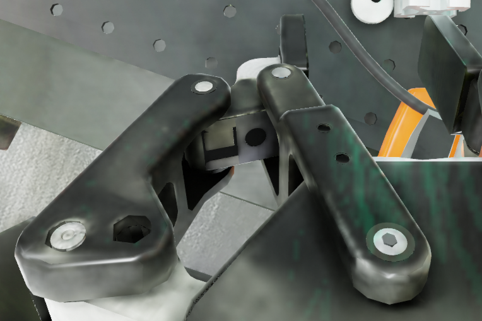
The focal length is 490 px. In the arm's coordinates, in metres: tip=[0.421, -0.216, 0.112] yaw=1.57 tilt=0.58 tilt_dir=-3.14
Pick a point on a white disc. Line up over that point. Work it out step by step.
White disc: at (370, 16)
Going straight down, the gripper lands at: (337, 56)
Offset right in the picture ≈ 0.014 m
Offset up in the picture ≈ 0.017 m
Picture right, in the arm's axes = (cos(yaw), sin(yaw)) = (cos(1.57), sin(1.57)) = (0.001, 1.000)
Picture up, in the arm's axes = (-sin(yaw), cos(yaw)) = (-1.000, 0.001)
Move = offset right · picture right + offset up · picture up = 0.014 · (0.001, 1.000) + 0.017 · (-1.000, 0.001) = (-0.017, 0.014) m
Target = tip + move = (0.421, -0.216) + (-0.017, 0.014) = (0.404, -0.202) m
Distance to move = √((-0.017)² + 0.014²) = 0.022 m
Already lined up (within 0.02 m)? 0.022 ≥ 0.02, so no
